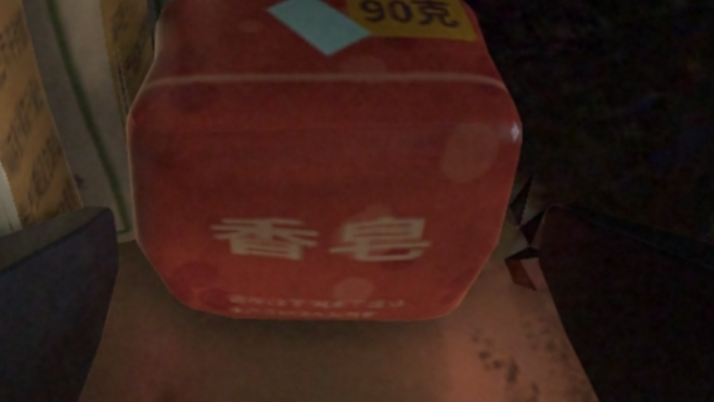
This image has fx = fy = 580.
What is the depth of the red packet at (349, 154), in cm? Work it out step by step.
True span: about 6.2 cm
Endpoints: (127, 154), (519, 154)
Span in pixels = 519 - 127 = 392 px
Distance from the camera = focal length * true span / span in pixels = 580 * 6.2 / 392 = 9.2 cm
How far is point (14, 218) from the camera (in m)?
0.073
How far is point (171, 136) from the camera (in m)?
0.084
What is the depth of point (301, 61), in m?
0.093
